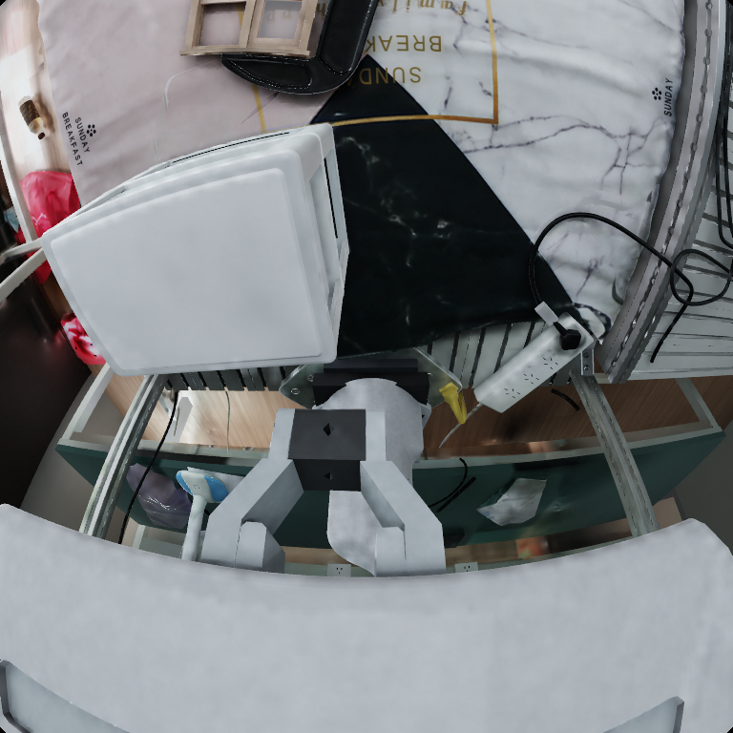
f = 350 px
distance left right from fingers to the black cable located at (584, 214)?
The left/right gap between the gripper fingers and the black cable located at (584, 214) measures 285 millimeters to the right.
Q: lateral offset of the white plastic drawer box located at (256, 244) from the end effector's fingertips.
To line the gripper up with the white plastic drawer box located at (256, 244), it needs to move 61 millimeters to the left.
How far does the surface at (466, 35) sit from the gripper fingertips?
The surface at (466, 35) is located 393 millimeters from the end effector's fingertips.
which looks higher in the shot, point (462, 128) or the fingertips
In the shot, point (462, 128) appears higher than the fingertips.
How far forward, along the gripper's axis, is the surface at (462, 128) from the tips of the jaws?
Along the gripper's pointing direction, the surface at (462, 128) lies ahead of the fingertips by 344 millimeters.
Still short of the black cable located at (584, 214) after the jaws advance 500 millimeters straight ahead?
No
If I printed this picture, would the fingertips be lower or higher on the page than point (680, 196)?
The fingertips are lower in the picture.
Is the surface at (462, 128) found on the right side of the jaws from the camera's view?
Yes
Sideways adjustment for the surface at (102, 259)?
The side-to-side move that centers the gripper on the surface at (102, 259) is 192 millimeters to the left.
